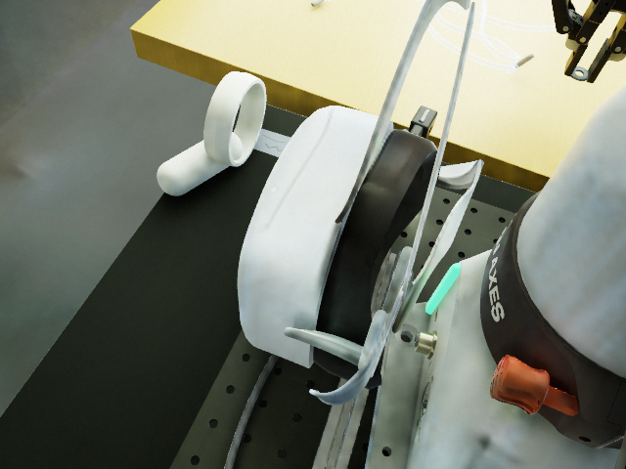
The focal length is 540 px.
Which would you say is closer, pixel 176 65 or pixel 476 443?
pixel 476 443

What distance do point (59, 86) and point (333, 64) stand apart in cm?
169.4

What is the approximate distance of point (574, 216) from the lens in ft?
0.666

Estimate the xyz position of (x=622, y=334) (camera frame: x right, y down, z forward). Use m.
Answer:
(0.117, 0.038, 0.204)

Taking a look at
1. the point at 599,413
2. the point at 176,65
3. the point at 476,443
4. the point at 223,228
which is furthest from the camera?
the point at 176,65

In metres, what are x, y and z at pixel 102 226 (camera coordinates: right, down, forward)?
(-0.641, -0.025, 1.632)

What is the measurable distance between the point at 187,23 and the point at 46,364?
418 millimetres

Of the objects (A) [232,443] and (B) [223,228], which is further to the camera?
(B) [223,228]

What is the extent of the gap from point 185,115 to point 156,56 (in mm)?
1326

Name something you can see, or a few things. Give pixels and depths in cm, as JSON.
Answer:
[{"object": "hand controller", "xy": [200, 167], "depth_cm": 46.8}, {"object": "headset", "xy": [288, 278], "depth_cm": 30.1}, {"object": "white cord", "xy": [514, 58], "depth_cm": 60.2}]

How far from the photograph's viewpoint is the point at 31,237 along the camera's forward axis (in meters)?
1.594

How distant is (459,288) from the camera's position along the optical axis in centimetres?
30.2

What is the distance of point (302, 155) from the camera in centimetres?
34.7

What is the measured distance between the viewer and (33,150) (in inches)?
70.15

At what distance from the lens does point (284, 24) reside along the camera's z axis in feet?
2.091

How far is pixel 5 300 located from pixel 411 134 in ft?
4.787

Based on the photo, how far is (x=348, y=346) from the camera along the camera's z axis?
29.0 cm

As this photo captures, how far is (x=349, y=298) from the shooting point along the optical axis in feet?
0.994
